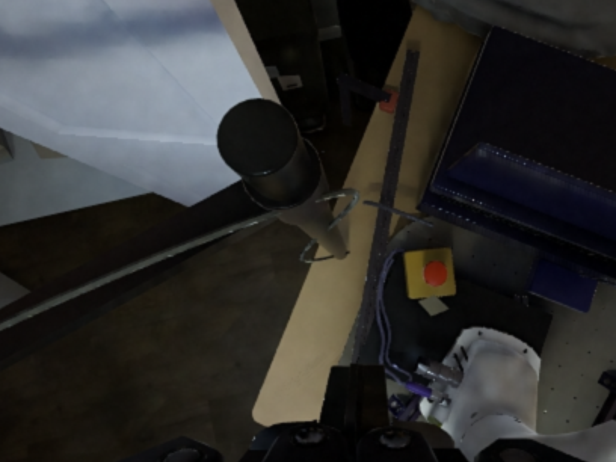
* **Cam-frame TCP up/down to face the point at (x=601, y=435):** Down
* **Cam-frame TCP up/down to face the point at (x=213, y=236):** Up
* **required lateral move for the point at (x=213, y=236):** Left
